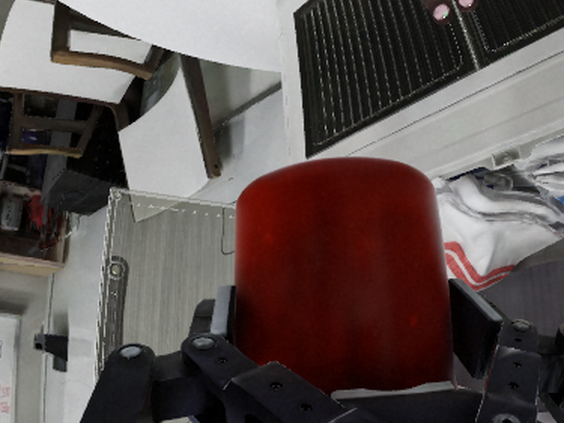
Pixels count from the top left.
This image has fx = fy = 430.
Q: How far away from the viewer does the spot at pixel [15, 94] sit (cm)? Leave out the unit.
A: 113.0
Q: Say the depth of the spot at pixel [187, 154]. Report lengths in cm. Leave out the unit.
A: 111.4
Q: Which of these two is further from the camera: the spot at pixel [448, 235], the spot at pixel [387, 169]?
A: spot at pixel [448, 235]
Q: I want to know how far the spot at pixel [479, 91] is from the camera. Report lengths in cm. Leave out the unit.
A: 28.9
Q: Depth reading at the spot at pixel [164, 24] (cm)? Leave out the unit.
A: 56.4
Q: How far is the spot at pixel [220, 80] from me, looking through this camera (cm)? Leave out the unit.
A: 124.0
